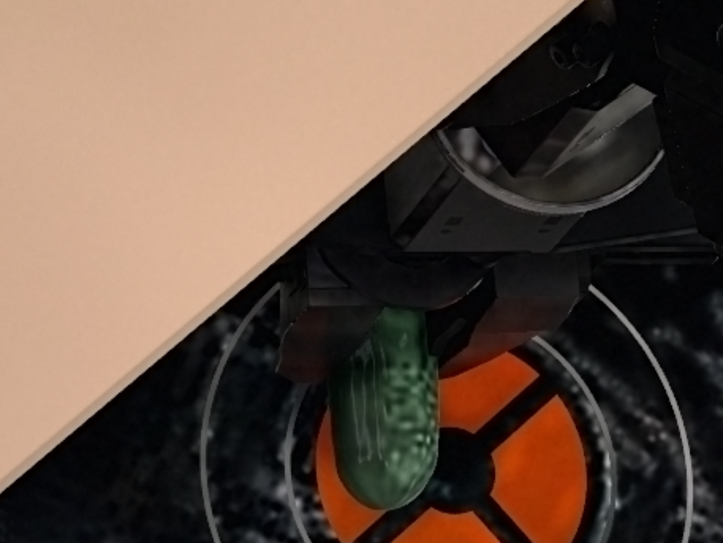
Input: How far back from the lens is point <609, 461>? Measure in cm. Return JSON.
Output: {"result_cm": 75.2}
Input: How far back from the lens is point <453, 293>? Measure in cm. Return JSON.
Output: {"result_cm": 66.5}
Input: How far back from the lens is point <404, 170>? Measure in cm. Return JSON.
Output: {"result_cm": 64.7}
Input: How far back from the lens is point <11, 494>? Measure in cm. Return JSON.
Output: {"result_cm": 72.2}
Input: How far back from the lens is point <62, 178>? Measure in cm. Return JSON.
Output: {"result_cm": 28.5}
